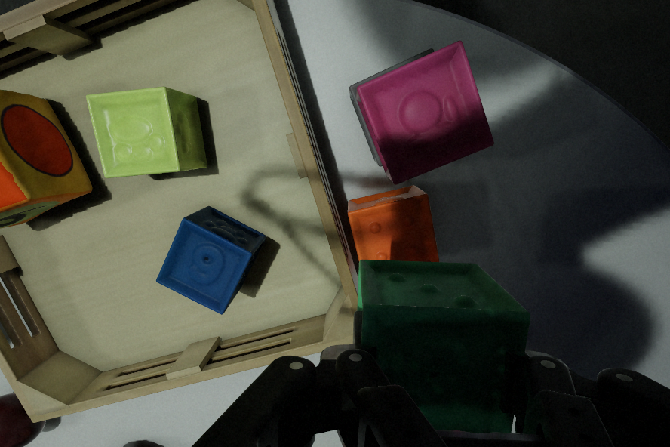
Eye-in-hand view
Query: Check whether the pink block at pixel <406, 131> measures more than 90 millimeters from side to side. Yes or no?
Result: no
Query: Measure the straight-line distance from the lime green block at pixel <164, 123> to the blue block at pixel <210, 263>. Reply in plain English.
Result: Approximately 98 millimeters.
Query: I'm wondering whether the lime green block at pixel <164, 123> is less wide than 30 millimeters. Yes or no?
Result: no
